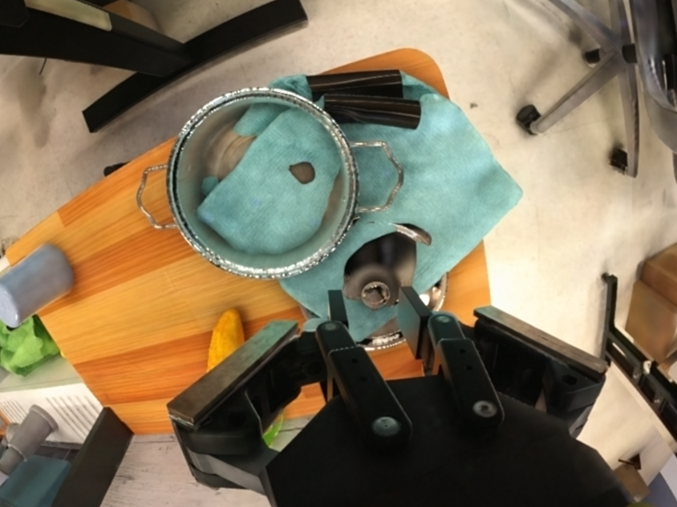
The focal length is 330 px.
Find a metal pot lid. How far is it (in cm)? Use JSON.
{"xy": [386, 261], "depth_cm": 20.0}
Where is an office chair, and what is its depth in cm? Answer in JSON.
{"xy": [610, 65], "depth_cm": 44.0}
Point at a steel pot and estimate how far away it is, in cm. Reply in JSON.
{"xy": [220, 155], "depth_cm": 18.4}
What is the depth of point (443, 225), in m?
0.19
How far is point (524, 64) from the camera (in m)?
0.61
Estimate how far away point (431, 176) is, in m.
0.17
